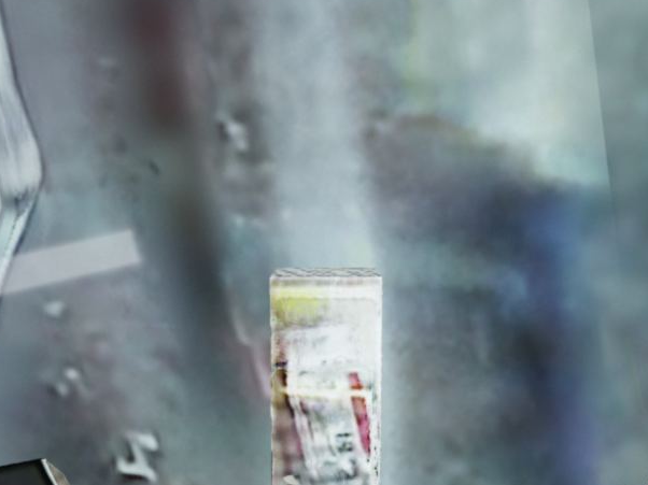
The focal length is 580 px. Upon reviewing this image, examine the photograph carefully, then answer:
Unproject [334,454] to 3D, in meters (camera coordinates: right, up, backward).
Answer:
(0.004, -0.073, -0.199)

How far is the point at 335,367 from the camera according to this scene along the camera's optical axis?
0.198 m

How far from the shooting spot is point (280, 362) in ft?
0.649

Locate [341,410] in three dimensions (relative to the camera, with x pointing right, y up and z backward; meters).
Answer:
(0.006, -0.057, -0.196)

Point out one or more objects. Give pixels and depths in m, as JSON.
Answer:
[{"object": "small medicine carton", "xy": [336, 317], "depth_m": 0.196}]

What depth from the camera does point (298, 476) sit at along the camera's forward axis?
200mm

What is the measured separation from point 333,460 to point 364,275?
6.5 centimetres

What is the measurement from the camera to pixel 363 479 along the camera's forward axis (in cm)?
19.9

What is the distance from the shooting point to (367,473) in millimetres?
198

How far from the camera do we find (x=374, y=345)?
0.646 ft

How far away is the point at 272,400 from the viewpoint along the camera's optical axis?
0.648 ft

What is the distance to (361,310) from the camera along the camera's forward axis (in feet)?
0.644

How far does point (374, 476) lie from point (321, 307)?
63mm

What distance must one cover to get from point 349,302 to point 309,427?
45 millimetres
